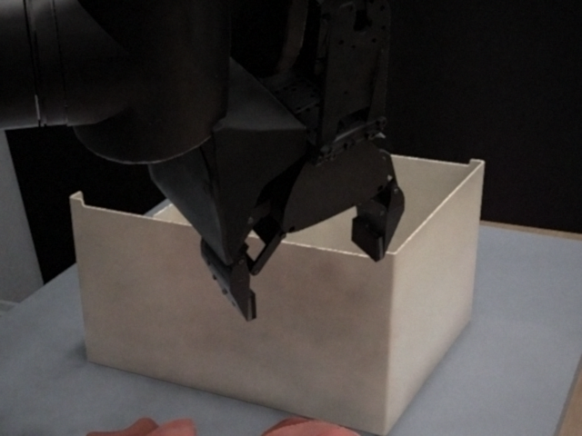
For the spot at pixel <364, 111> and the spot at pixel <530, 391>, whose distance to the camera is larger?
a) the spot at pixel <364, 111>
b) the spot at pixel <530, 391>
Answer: b
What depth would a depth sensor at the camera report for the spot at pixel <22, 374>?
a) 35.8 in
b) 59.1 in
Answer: a
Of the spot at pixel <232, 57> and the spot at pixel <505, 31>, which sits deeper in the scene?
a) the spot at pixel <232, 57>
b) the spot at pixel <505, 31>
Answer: b
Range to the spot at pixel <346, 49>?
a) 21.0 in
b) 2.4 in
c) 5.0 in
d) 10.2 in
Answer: a
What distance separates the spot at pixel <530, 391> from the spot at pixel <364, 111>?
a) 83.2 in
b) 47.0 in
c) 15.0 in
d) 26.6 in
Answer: c
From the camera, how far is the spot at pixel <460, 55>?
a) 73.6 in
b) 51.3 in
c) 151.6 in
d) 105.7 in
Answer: a
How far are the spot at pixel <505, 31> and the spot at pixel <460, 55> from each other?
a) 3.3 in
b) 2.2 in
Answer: a
